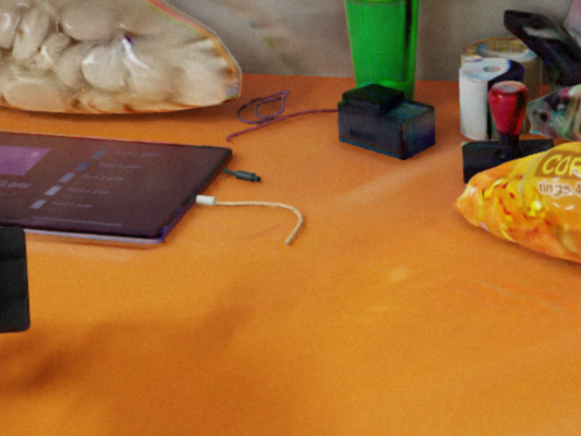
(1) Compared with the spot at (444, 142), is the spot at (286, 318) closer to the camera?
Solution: Yes
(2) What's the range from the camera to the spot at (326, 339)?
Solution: About 116 centimetres
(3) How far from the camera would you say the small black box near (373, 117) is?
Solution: About 142 centimetres
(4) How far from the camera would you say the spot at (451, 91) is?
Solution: About 155 centimetres
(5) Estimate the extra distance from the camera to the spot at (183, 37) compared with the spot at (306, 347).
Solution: About 34 centimetres
